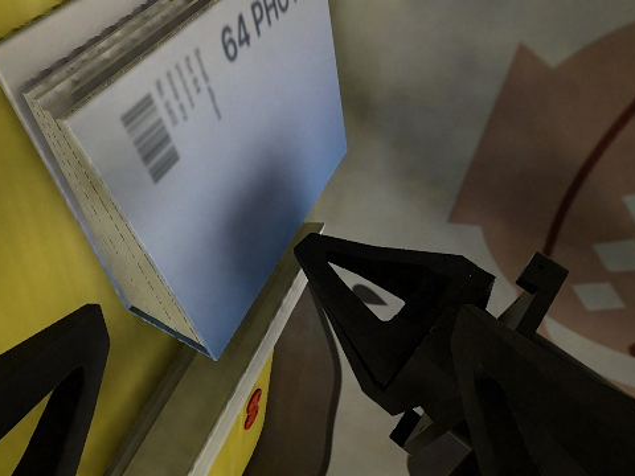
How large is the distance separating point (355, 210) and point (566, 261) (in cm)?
14.5

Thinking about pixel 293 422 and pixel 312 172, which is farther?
pixel 293 422

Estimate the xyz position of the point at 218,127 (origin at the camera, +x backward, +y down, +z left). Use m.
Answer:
(-0.166, -0.040, 0.036)

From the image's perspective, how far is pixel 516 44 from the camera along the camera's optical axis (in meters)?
0.240

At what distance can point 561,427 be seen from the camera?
7.6 cm

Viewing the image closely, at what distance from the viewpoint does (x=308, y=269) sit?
0.711 ft

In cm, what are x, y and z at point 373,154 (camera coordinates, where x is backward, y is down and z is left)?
(-31.8, -5.8, -3.9)

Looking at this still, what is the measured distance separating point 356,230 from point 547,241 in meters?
0.134

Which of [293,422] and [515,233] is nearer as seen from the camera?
[515,233]

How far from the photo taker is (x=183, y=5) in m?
0.151

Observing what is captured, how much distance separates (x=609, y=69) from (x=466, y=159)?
8.5 centimetres

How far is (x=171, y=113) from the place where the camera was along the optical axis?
14.3 centimetres

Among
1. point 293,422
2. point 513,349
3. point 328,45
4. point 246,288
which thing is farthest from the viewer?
point 293,422

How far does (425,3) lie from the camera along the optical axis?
0.252 m

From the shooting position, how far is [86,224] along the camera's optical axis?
0.506ft

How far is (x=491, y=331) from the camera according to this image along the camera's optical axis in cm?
9.8

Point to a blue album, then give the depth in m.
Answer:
(166, 188), 0.147 m

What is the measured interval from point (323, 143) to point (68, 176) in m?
0.144
